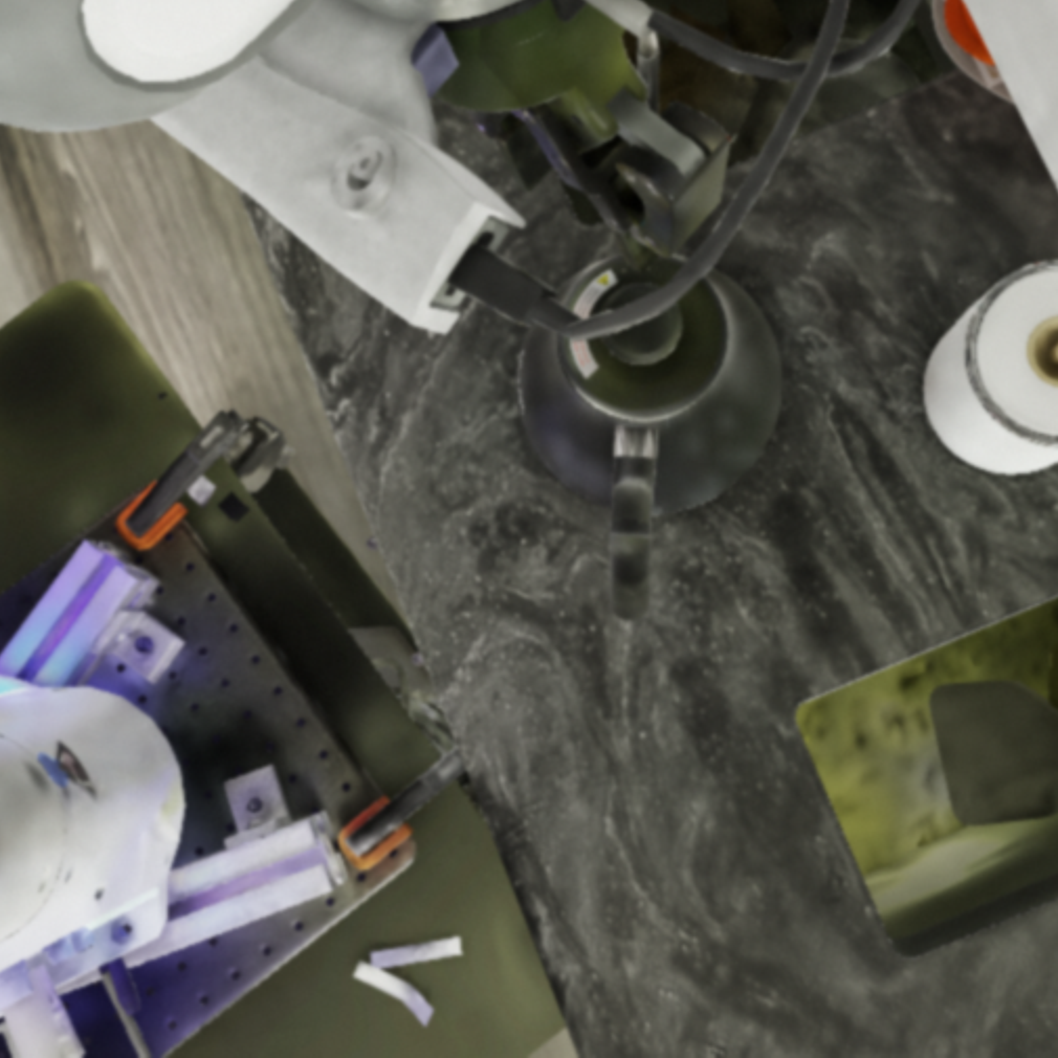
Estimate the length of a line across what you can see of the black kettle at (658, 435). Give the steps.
Real span ≈ 13.6 cm
Edge pixels: (561, 483), (783, 375)
Span in pixels = √((783 - 561)² + (483 - 375)²) = 247 px
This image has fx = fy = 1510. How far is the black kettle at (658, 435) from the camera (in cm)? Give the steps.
Depth = focal length · real span / span in pixels = 1510 · 13.6 / 247 = 83.1 cm
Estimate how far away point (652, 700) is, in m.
0.85
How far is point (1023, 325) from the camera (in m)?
0.73
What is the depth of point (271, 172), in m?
0.39
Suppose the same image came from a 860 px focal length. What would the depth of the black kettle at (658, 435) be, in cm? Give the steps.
Depth = focal length · real span / span in pixels = 860 · 13.6 / 247 = 47.4 cm
